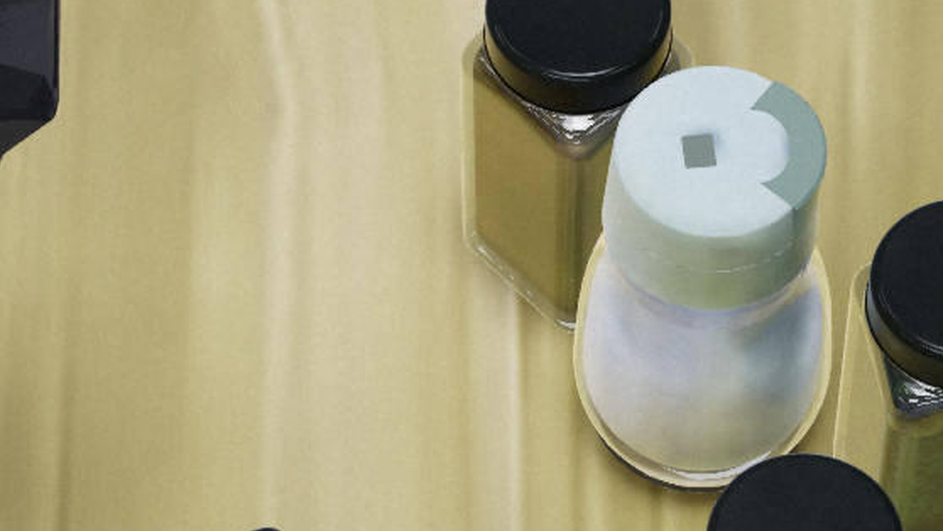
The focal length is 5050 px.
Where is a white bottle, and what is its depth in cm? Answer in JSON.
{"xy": [639, 369], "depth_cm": 116.0}
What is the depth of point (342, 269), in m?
1.238
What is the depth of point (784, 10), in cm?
127.7
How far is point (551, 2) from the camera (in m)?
1.151
